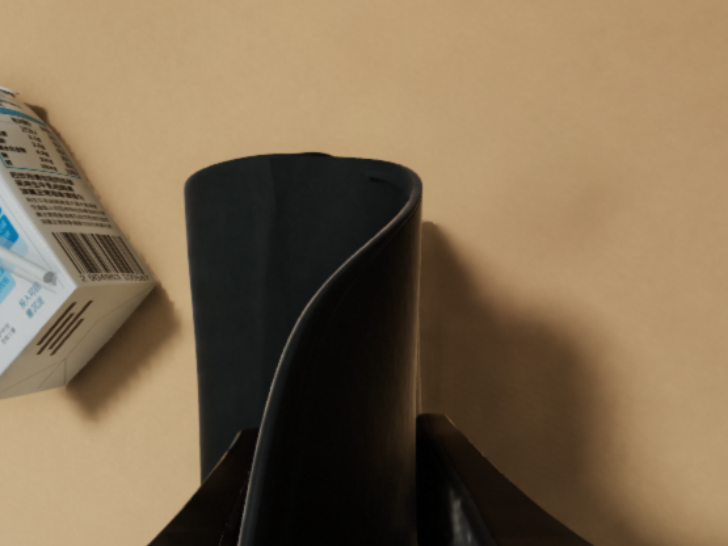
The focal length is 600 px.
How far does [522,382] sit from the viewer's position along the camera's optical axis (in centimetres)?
17.9

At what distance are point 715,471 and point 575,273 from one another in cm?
6.4

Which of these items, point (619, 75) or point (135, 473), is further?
point (135, 473)

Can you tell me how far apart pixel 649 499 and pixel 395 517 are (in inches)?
4.84

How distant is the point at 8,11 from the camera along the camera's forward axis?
23.9 centimetres

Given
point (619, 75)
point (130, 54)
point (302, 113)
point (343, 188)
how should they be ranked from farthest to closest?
point (130, 54)
point (302, 113)
point (619, 75)
point (343, 188)

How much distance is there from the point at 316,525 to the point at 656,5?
163 millimetres

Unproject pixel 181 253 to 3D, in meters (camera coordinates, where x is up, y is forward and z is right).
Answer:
(0.007, 0.217, -0.066)

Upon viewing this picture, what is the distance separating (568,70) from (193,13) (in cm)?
12.8

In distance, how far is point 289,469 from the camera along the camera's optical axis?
61 mm

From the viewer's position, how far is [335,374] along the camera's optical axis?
0.071 meters

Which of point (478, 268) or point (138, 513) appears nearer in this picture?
point (478, 268)

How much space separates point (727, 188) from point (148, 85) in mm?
189

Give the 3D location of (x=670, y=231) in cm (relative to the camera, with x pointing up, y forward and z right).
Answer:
(1.1, 16.5, 8.3)

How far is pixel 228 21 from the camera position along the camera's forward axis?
0.207 metres

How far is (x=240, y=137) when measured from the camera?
0.207 m

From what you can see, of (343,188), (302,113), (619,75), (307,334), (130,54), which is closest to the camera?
(307,334)

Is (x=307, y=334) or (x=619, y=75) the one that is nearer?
(x=307, y=334)

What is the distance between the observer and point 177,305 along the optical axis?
0.718ft

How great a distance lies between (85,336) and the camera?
214 mm

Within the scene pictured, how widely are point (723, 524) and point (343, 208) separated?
13.8cm

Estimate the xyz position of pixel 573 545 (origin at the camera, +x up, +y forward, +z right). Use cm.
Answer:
(-3.3, 7.2, 2.5)

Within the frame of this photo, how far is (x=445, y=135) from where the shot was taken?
0.603ft
